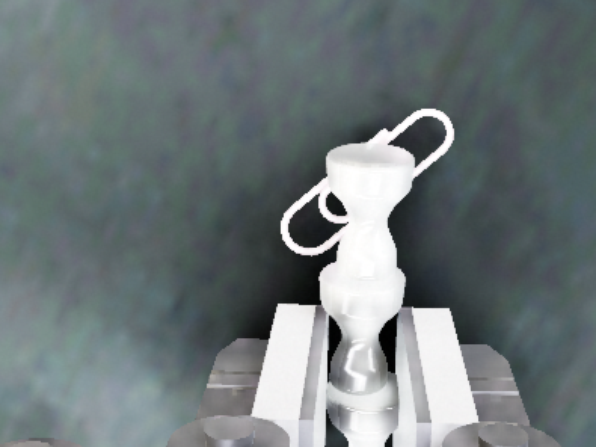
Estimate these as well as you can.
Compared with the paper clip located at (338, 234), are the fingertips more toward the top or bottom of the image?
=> Bottom.
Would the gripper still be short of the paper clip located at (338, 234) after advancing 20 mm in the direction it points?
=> No.
